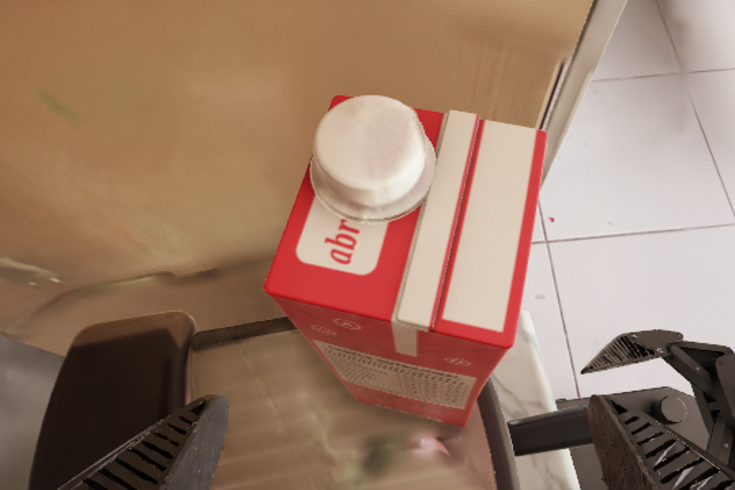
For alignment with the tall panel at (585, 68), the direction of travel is right.
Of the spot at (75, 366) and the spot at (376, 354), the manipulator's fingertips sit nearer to the spot at (376, 354).
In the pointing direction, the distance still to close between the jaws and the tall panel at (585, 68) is 0.164 metres.
